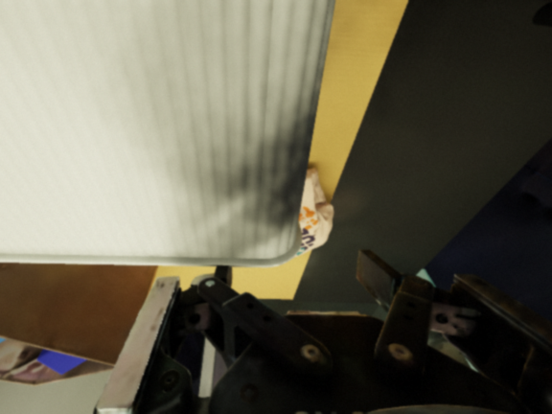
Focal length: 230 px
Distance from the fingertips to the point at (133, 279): 45.0 cm.
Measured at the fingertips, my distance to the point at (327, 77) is 28.1 cm.
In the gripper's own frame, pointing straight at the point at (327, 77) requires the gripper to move up.
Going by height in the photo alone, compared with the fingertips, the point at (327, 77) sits higher.
